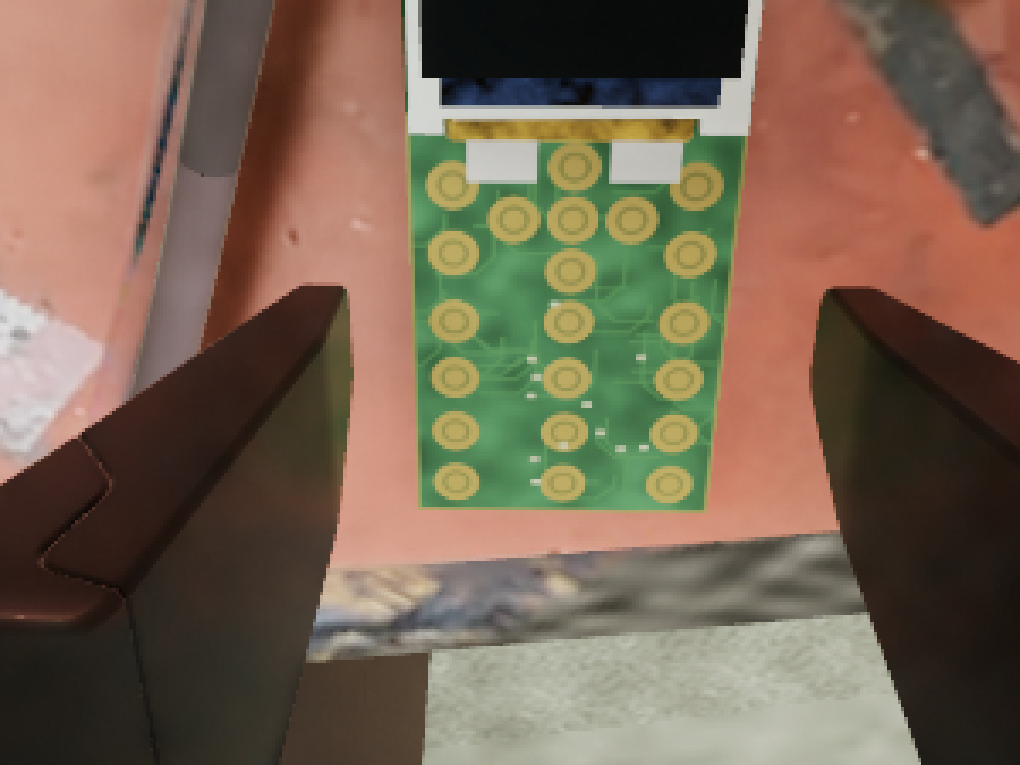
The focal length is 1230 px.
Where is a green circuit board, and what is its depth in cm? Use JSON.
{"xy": [511, 334], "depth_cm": 13.0}
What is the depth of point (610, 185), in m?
0.121
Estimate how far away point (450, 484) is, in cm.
14.0
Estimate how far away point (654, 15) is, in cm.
11.0
